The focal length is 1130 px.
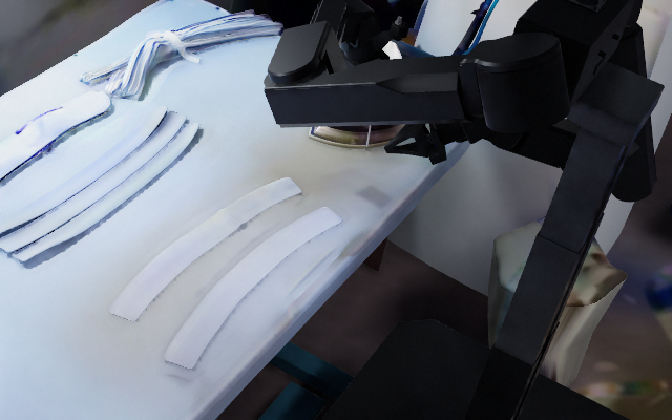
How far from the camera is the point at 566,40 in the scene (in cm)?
159.4

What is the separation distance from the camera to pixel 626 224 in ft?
11.237

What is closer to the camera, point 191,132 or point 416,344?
point 191,132

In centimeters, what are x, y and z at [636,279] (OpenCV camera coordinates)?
(86.0, 20.0, 322.4)

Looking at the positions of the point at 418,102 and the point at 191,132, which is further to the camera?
the point at 191,132

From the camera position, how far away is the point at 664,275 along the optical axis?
3263 mm

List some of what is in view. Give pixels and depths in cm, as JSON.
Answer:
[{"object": "white fabric strip", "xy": [166, 267], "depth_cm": 179.8}]

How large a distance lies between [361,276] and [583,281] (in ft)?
2.195

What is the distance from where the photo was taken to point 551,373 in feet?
8.851

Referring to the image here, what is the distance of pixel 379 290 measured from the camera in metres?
2.990

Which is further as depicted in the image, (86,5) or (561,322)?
(86,5)

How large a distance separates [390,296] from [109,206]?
1237mm

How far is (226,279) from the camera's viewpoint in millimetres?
1799

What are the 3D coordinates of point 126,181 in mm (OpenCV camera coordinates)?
(-362, -50, 1947)

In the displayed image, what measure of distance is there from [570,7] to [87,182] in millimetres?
848

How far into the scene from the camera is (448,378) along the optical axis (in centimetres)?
242.9

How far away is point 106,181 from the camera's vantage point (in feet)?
6.354

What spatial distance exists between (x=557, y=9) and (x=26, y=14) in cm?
153.9
